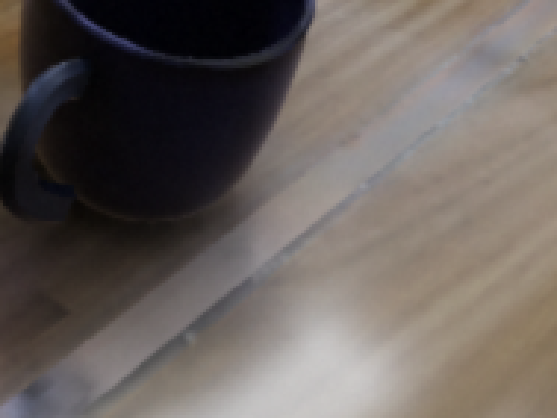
<question>Work out how far the spot at pixel (x=101, y=272) is from the dark blue mug at (x=131, y=122). No need to be exact.</question>
<answer>~6 cm</answer>
<question>Not the pixel distance, the real one: how far is the spot at pixel (x=148, y=304) from the spot at pixel (x=299, y=357)? No need to be exact.</question>
<answer>~5 cm</answer>
<question>I'd like the distance from the camera to the dark blue mug at (x=131, y=122). No need to be exact.</question>
<answer>~43 cm</answer>
